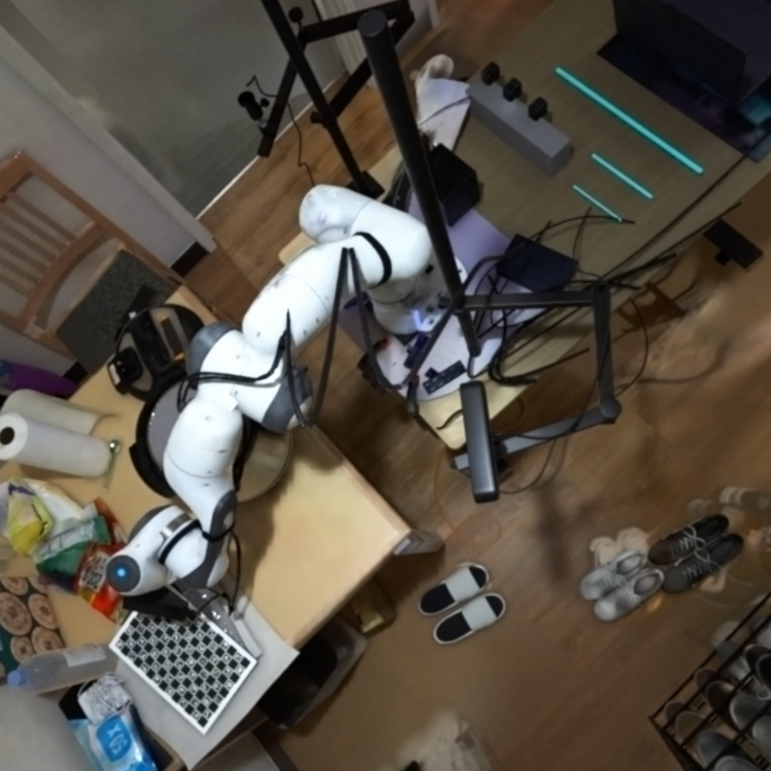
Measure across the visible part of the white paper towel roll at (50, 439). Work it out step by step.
Physical size ≈ 16.6 cm
Endpoints: (44, 468), (59, 398)
Apparent size = √((59 - 44)² + (468 - 398)²) = 72 px
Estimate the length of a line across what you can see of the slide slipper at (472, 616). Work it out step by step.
Physical size ≈ 26.0 cm
Endpoints: (434, 636), (504, 600)
Apparent size = √((504 - 434)² + (636 - 600)²) = 79 px
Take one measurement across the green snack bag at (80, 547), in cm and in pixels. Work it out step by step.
Physical size ≈ 18.7 cm
Endpoints: (36, 567), (109, 534)
Apparent size = √((109 - 36)² + (567 - 534)²) = 80 px
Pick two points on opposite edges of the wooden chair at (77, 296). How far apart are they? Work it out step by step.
Physical size ≈ 46.6 cm
Endpoints: (42, 342), (126, 233)
Apparent size = √((126 - 42)² + (342 - 233)²) = 138 px
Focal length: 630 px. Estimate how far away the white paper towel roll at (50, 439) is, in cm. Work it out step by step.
Depth = focal length × physical size / apparent size = 630 × 16.6 / 72 = 145.2 cm
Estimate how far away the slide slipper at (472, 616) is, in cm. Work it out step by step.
Depth = focal length × physical size / apparent size = 630 × 26.0 / 79 = 207.3 cm
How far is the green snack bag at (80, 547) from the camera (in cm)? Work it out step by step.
Depth = focal length × physical size / apparent size = 630 × 18.7 / 80 = 147.3 cm
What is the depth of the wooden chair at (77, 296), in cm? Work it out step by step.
Depth = focal length × physical size / apparent size = 630 × 46.6 / 138 = 212.7 cm
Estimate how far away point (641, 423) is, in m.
2.068
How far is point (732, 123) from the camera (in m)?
1.364
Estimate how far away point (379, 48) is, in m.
0.554
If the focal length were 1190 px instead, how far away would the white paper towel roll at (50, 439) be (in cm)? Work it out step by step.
Depth = focal length × physical size / apparent size = 1190 × 16.6 / 72 = 274.4 cm
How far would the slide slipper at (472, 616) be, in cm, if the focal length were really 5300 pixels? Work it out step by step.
Depth = focal length × physical size / apparent size = 5300 × 26.0 / 79 = 1744.3 cm
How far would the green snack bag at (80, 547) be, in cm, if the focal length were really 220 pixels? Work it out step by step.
Depth = focal length × physical size / apparent size = 220 × 18.7 / 80 = 51.4 cm
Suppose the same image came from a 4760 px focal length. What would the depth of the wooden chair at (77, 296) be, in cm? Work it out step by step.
Depth = focal length × physical size / apparent size = 4760 × 46.6 / 138 = 1607.4 cm
